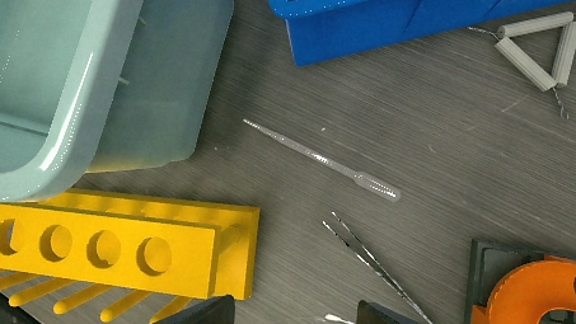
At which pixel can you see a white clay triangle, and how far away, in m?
(565, 51), 0.201 m

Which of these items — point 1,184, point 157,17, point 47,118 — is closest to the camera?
point 1,184

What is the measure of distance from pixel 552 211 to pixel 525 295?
73mm

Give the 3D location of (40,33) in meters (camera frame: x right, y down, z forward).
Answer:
(-0.263, -0.138, 0.277)

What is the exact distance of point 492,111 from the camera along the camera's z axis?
0.709ft

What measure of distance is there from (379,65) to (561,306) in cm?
22.3

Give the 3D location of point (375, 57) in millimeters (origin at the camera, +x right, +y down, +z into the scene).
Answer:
(82, -98, 232)

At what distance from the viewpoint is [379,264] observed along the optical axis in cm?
21.5

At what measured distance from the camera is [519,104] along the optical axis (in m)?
0.21

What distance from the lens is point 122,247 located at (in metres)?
0.16

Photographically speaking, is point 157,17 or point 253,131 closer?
point 157,17

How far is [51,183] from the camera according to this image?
0.11 metres

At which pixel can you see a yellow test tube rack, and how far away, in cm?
(115, 256), 24.2 cm

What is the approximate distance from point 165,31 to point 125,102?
0.05 metres

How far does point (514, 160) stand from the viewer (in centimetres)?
21.2

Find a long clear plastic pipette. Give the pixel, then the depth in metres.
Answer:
(383, 191), 0.214 metres

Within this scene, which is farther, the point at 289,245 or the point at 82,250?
the point at 289,245

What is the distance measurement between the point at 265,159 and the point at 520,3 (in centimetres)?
25.1

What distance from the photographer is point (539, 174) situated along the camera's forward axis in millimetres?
209

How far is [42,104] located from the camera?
27.3 centimetres
